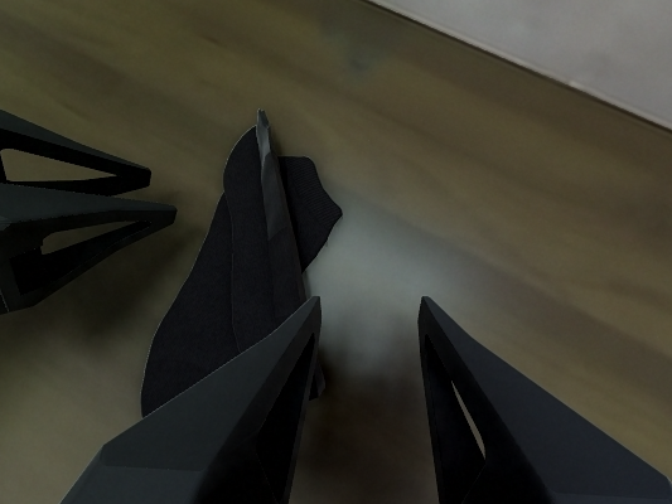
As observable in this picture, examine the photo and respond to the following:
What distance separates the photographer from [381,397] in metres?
0.172

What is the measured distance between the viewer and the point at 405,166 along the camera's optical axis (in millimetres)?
208

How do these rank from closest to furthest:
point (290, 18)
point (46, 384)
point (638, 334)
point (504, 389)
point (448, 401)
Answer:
point (504, 389)
point (448, 401)
point (638, 334)
point (46, 384)
point (290, 18)

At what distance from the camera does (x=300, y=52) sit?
243 millimetres

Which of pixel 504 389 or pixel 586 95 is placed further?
pixel 586 95

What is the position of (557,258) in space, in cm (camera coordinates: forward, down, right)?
(18.0, 0.5, 15.9)

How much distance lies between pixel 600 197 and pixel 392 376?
0.666 feet

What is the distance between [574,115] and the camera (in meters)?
0.204

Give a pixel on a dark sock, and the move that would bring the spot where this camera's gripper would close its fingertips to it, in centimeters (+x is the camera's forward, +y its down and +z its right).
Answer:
[265,295], offset (7.1, 0.5, -5.9)

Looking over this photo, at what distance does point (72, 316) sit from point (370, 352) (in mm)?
204

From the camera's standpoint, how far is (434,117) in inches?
8.49

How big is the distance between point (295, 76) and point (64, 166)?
19.4 centimetres

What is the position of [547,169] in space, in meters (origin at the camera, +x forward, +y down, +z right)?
(0.196, -0.064, 0.165)

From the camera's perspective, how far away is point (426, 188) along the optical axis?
202 mm

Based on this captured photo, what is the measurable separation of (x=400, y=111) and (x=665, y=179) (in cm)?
21.0

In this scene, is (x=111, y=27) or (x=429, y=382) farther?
(x=111, y=27)

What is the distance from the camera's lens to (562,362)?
0.164m

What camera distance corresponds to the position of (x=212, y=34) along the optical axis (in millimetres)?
256
